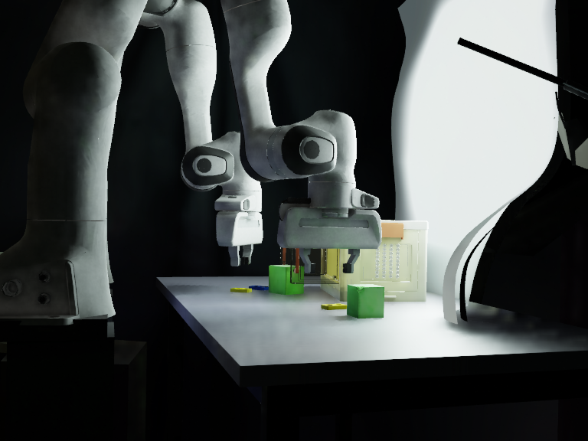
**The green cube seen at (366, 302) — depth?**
Approximately 118.1cm

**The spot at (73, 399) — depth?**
Approximately 95.9cm

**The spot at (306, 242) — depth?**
Approximately 124.6cm

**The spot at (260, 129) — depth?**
Approximately 127.6cm

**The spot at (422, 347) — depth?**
Approximately 92.4cm

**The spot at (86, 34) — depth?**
Approximately 102.4cm

